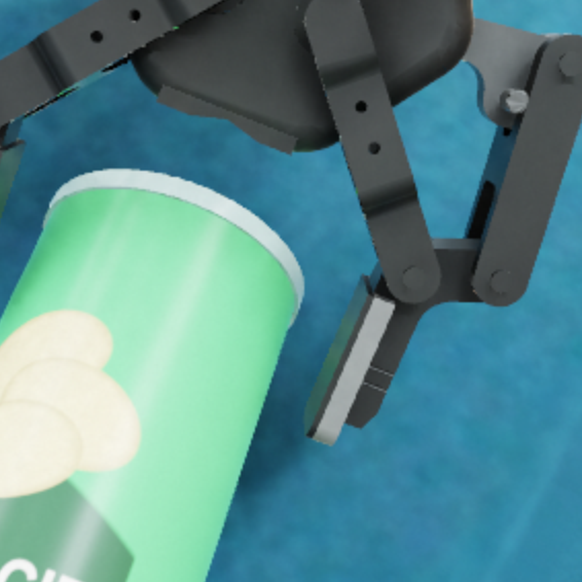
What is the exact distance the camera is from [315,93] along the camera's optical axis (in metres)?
0.237

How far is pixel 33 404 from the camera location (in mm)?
227

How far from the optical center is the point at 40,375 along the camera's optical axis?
231mm

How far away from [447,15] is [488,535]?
0.147 m

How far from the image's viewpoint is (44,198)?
12.73 inches

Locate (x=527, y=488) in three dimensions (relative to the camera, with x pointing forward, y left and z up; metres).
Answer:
(0.319, -0.067, -0.056)

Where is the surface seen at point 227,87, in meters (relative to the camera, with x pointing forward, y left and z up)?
(0.237, 0.014, 0.043)

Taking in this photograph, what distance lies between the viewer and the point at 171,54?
9.27 inches

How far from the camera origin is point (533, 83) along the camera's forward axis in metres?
0.236

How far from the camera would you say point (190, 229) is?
0.251m

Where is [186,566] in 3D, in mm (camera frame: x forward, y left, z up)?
(229, 22, -57)

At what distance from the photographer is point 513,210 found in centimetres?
24.2

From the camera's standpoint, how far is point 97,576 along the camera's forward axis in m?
0.212

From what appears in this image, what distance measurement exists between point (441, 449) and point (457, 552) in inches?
1.17
